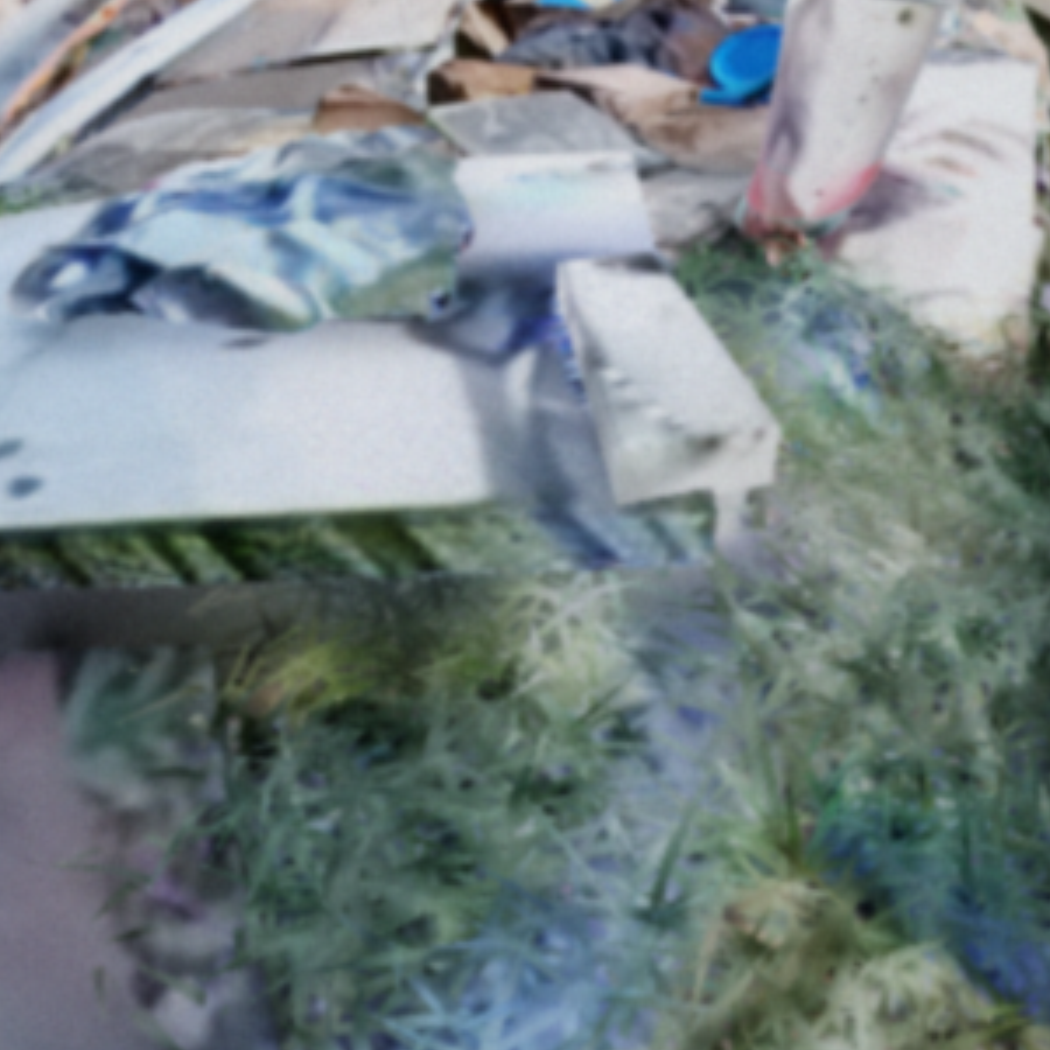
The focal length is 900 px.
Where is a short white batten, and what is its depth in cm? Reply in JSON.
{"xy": [698, 397], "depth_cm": 14.8}
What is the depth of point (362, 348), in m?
0.186
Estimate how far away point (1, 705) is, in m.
0.159
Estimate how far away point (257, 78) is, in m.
0.556
